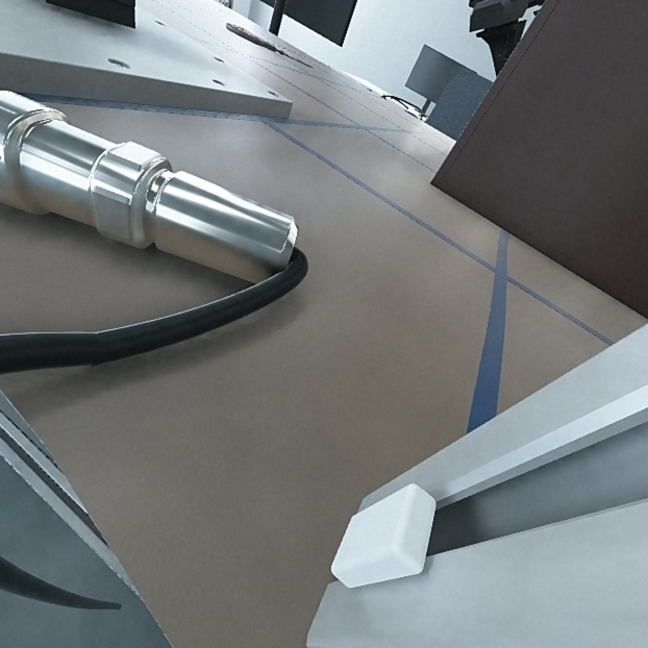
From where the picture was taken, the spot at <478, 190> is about 34 cm away.
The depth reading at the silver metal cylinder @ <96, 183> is 8 cm.
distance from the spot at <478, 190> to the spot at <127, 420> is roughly 39 cm
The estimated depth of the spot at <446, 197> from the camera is 34 cm.
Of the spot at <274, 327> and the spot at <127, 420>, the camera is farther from the spot at <274, 327>.
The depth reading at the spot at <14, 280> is 8 cm.
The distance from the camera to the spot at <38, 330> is 7 cm.
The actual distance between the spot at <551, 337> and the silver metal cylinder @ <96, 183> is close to 23 cm.
